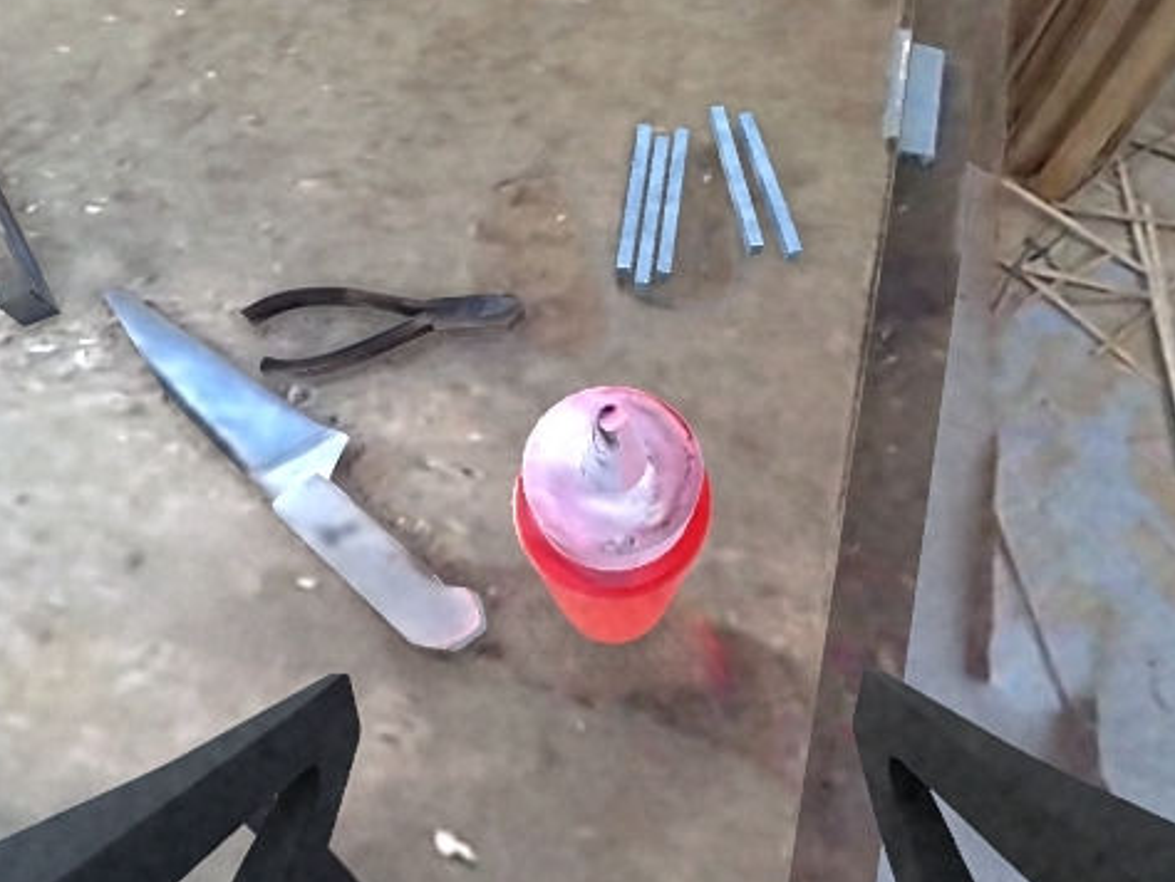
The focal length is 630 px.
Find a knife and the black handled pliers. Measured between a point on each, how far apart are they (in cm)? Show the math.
Knife: at (387, 576), depth ≈ 30.7 cm
Black handled pliers: at (440, 315), depth ≈ 35.8 cm
Gap in the image plane ≈ 14.2 cm
Depth gap = 35.8 − 30.7 = 5.1 cm
Total distance = √(gap in the image plane² + depth gap²) = √(14.2² + 5.1²) = 15.1 cm
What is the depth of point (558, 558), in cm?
16.5
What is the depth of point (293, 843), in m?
0.091
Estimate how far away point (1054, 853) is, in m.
0.064
